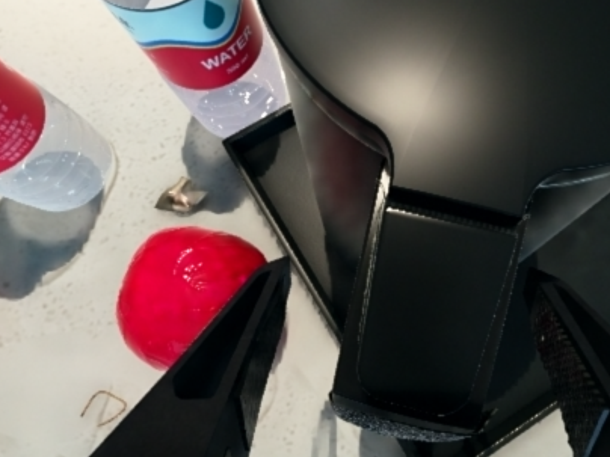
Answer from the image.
estimated depth of the point at <559, 172> ... 2.8 inches.
distance camera to the point at <172, 24> ... 7.7 inches.
farther from viewpoint the point at <100, 217> vs the point at <499, 432> ... The point at <100, 217>.
the point at <408, 58> depth ... 3.1 inches.
the point at <194, 293> z distance from camera ... 7.7 inches.
the point at <497, 142> distance from viewpoint ... 2.9 inches.
